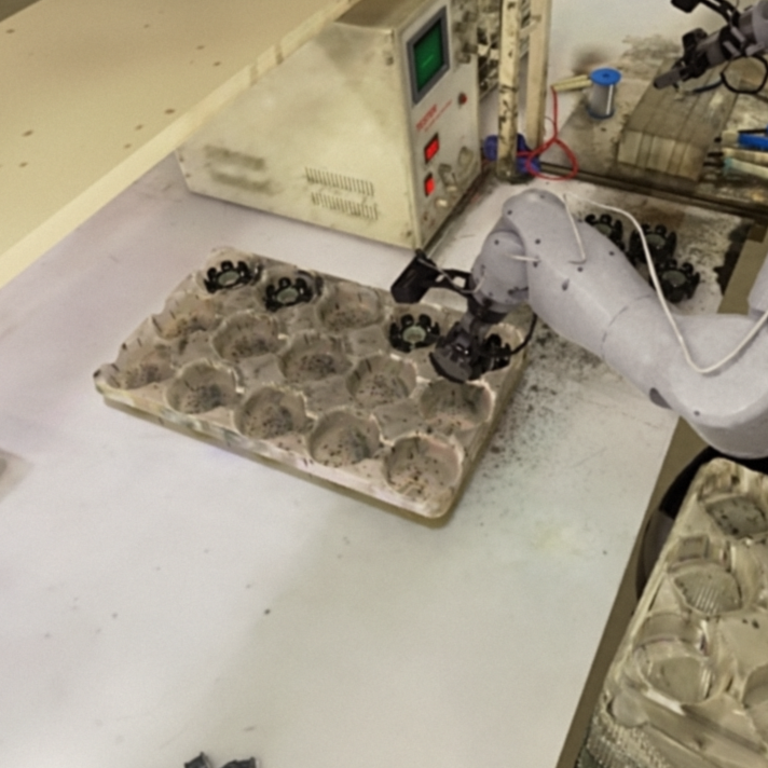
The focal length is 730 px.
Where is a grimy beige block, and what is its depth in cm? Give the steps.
Location: (689, 126)
Opposite edges: (633, 110), (713, 146)
Apparent span = sqrt((713 - 633)^2 + (146 - 110)^2) = 88 px
True span: about 17.7 cm
Distance = focal length * true span / apparent span = 730 * 17.7 / 88 = 146.8 cm
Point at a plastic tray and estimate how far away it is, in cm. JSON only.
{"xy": [350, 425], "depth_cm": 106.8}
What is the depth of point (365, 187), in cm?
128.7
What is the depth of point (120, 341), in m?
1.257
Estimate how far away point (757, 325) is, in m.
0.569
